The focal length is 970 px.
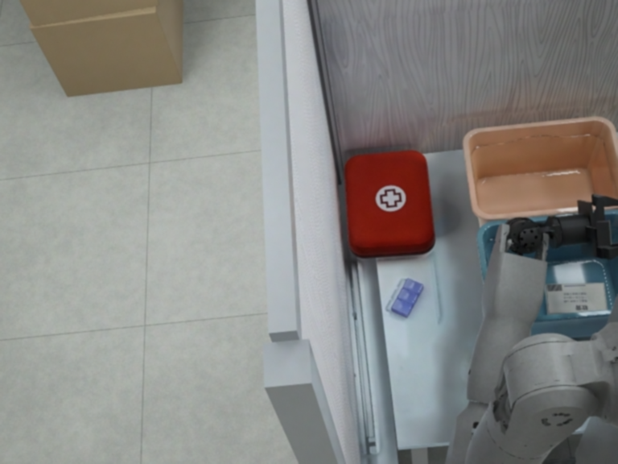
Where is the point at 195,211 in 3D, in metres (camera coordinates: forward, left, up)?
(3.172, 0.369, 0.067)

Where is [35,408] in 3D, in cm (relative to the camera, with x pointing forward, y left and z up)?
(290.0, 81.5, -52.7)

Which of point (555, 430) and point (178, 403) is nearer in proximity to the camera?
point (555, 430)

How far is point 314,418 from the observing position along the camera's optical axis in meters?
0.892

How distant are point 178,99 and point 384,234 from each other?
149.4 cm

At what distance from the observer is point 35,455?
282.9 centimetres

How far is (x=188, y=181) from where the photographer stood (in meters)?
3.233

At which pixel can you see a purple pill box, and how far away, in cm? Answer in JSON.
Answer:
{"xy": [410, 295], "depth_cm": 210.5}

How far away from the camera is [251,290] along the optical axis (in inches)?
118.45

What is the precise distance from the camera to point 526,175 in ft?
7.328

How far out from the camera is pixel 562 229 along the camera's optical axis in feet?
5.871

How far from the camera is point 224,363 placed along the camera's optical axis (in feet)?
9.515

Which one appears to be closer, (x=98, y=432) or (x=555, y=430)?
(x=555, y=430)

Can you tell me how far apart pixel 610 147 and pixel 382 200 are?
0.501m

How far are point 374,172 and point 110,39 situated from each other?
1.379m

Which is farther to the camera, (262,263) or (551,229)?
(262,263)

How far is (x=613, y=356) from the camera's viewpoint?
52.16 inches

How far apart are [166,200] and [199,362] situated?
0.592 meters
